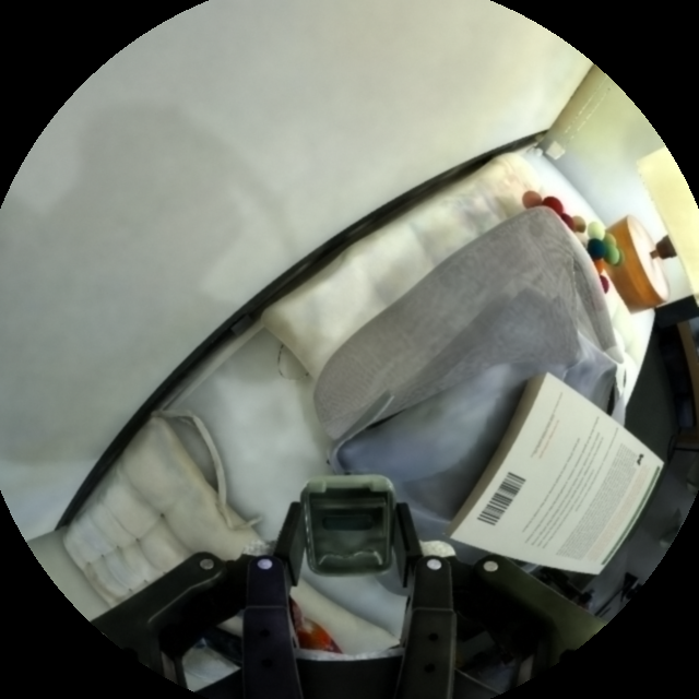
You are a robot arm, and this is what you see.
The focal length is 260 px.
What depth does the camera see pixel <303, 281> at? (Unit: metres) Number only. 0.253
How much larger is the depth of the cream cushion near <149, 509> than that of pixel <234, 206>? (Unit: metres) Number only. 0.074
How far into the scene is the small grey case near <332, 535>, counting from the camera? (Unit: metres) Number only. 0.102
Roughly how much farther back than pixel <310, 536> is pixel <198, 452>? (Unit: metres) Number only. 0.151
